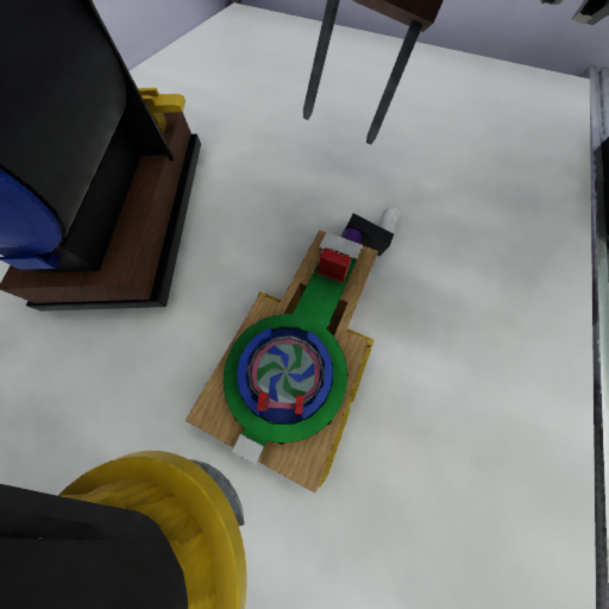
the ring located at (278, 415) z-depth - 15.2 centimeters
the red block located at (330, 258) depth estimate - 16.9 centimeters
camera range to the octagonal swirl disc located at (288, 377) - 15.8 centimeters
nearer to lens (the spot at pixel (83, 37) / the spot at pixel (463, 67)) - The spot at pixel (83, 37)
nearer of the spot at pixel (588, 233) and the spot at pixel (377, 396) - The spot at pixel (377, 396)
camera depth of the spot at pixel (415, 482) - 16.9 centimeters
